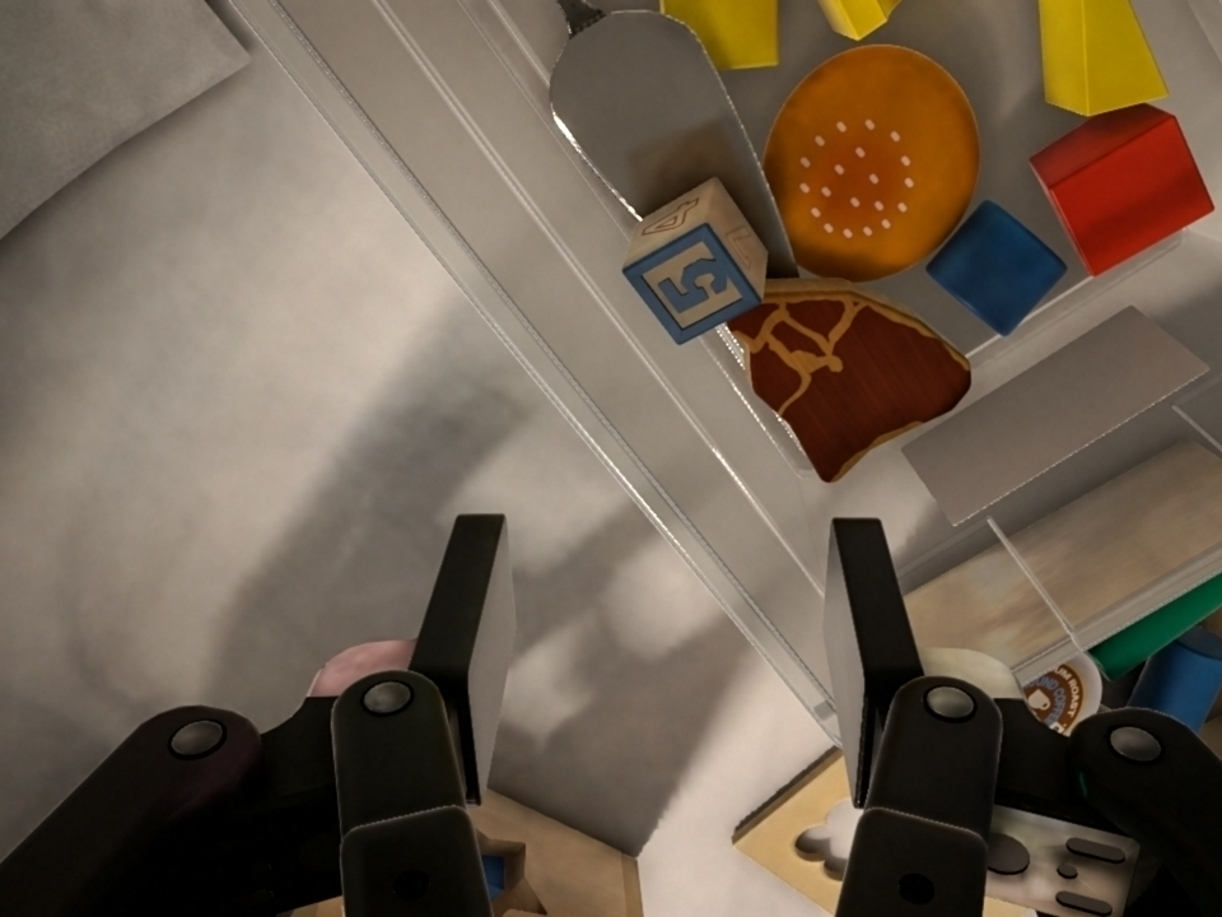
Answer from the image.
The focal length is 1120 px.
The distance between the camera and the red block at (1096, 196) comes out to 32.7 cm.
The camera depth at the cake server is 31.7 cm.
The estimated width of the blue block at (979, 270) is 3.5 cm.
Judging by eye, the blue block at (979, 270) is 33.8 cm from the camera.
